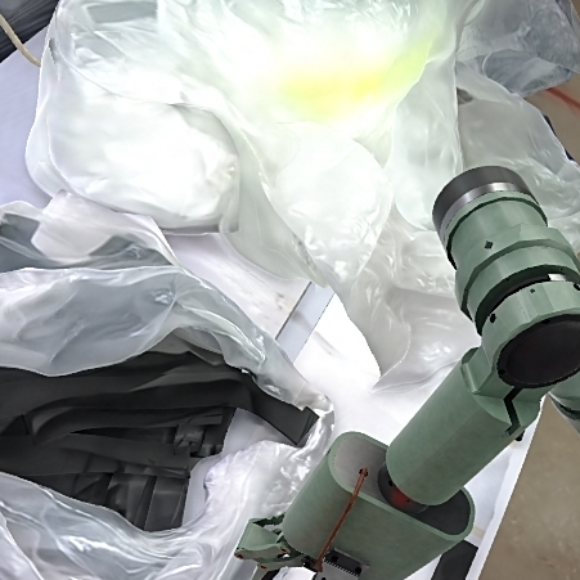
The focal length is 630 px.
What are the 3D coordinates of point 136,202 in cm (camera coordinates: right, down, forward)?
(-16.3, -9.8, 66.2)

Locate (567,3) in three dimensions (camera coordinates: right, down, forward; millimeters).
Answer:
(427, -464, 851)

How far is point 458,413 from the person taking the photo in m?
0.280

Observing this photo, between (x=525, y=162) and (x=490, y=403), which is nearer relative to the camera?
(x=490, y=403)

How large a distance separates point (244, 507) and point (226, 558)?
0.060 m

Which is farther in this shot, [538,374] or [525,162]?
[525,162]

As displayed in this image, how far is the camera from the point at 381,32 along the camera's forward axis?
0.559m

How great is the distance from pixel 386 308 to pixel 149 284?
0.721 ft

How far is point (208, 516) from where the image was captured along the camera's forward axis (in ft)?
1.765

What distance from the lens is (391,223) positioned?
61.3 cm

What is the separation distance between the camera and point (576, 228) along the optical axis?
0.759m

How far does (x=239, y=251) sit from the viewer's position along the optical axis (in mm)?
719

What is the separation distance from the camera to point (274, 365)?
619mm

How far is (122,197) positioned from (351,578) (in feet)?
1.515

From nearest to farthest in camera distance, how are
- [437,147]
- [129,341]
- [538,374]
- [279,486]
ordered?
1. [538,374]
2. [129,341]
3. [279,486]
4. [437,147]

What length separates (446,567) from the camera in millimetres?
599

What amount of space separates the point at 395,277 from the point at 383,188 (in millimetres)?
88

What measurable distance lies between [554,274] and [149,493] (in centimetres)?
45.9

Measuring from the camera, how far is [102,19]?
1.957 ft

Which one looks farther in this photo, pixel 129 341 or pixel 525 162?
pixel 525 162

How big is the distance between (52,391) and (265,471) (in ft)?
0.738

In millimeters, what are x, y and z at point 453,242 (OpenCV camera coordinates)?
(81, -25, 305)

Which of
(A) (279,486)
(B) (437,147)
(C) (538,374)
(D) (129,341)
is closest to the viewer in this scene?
(C) (538,374)
